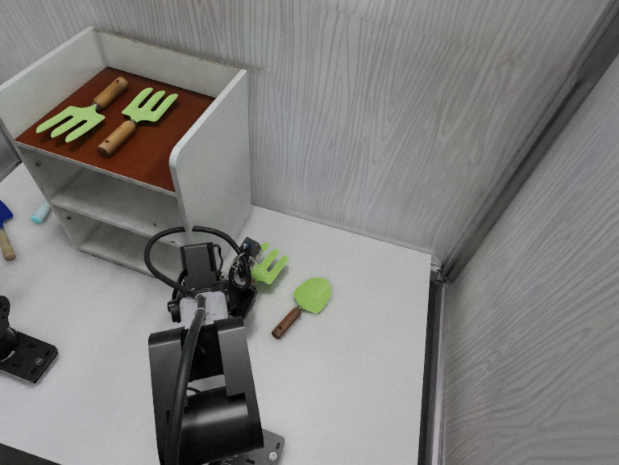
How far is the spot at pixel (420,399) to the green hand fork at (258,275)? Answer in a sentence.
That's roughly 41.3 cm.
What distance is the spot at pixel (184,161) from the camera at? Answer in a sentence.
The camera is 62.0 cm from the spot at pixel (184,161).
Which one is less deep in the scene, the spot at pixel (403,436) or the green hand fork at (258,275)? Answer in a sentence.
I'd say the spot at pixel (403,436).
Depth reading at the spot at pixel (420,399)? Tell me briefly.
About 80.6 cm.
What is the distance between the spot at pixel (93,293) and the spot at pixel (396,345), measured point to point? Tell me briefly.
roughly 66.1 cm
